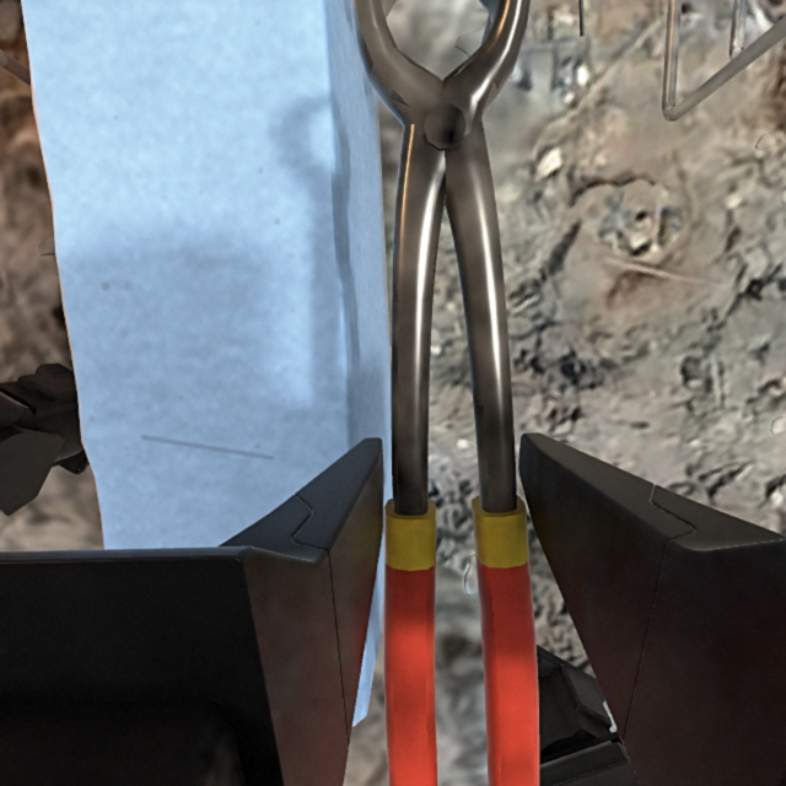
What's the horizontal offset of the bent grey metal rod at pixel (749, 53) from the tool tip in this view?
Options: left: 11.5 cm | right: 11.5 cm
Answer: right: 11.5 cm
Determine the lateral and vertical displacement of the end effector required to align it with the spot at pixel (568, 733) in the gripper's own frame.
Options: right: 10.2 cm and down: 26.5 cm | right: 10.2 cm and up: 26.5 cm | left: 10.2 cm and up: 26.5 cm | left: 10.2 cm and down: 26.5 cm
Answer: right: 10.2 cm and down: 26.5 cm
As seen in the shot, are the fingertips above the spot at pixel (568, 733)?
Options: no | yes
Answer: yes
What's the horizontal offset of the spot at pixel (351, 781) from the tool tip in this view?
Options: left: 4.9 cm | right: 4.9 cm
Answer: left: 4.9 cm
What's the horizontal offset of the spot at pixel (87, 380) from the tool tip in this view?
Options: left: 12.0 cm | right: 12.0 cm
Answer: left: 12.0 cm
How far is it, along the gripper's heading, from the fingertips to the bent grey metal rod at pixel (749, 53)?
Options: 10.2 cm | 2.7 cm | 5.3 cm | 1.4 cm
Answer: 10.2 cm
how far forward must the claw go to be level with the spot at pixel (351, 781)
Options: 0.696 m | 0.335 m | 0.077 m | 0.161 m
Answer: 0.161 m
